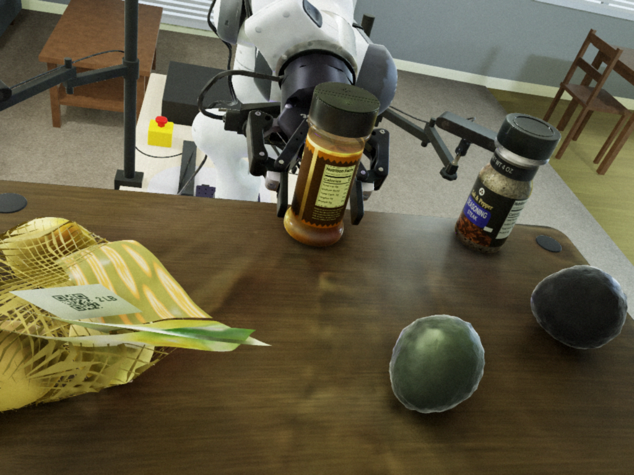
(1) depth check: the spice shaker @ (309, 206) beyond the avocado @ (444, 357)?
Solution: Yes.
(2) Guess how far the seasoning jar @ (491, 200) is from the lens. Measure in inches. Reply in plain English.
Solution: The depth of the seasoning jar @ (491, 200) is 20.6 in.
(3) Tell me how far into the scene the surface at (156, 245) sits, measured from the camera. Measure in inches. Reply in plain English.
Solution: In this image, the depth of the surface at (156, 245) is roughly 18.2 in.
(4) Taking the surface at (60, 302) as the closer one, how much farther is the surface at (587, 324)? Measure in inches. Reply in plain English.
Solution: In this image, the surface at (587, 324) is behind the surface at (60, 302) by roughly 5.0 in.
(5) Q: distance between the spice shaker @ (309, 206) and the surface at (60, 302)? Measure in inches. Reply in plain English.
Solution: The straight-line distance between the spice shaker @ (309, 206) and the surface at (60, 302) is 9.2 in.
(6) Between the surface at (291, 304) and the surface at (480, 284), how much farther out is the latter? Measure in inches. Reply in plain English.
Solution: Along the optical axis, the surface at (480, 284) is offset behind the surface at (291, 304) by 2.9 in.
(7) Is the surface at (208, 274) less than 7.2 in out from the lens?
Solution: No.
